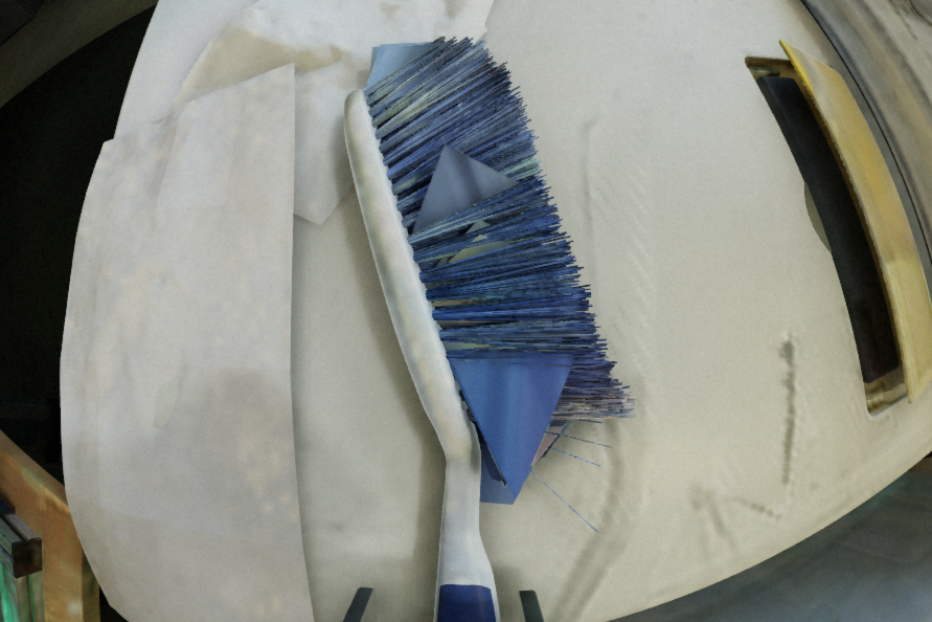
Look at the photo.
tool tip to the yellowish rectangular strip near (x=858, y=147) = 311 mm
Wrist-cam up/down from the gripper axis toward the flat white rectangle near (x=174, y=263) = up
pixel (x=168, y=505) relative to gripper = left 128 mm, up 24 mm, forward 12 mm
fingertip-to-pixel (x=724, y=80) distance = 301 mm
left or right from the fingertips to the flat white rectangle = left
